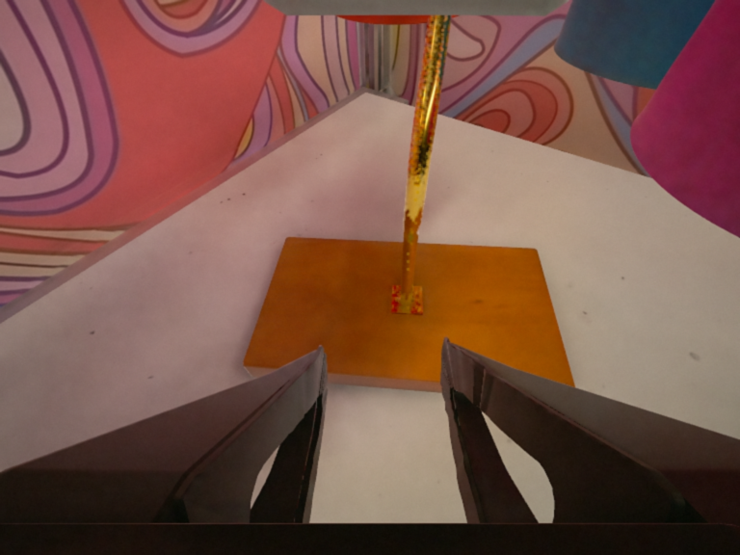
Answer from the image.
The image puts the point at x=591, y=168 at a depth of 377 millimeters.
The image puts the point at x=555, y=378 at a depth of 210 millimeters.
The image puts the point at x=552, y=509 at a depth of 188 millimeters.
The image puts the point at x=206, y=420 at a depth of 44 millimeters.
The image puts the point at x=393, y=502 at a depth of 192 millimeters.
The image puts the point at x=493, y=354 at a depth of 222 millimeters.
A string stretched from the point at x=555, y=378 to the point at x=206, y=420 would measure 219 millimeters.
